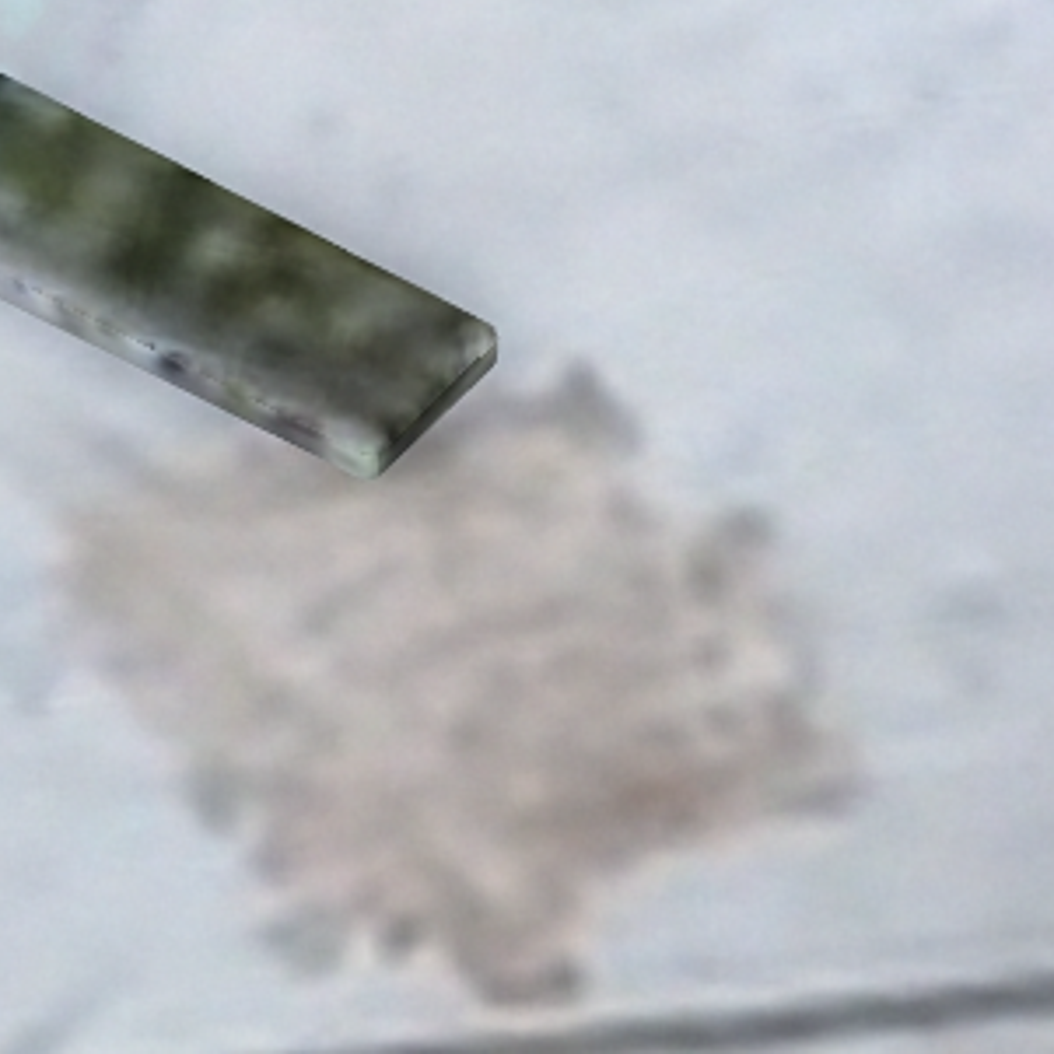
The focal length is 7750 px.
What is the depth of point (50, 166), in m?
0.43
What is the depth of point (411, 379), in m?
0.43
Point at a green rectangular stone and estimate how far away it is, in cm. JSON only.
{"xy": [260, 313], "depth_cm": 42.9}
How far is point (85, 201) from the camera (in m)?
0.43
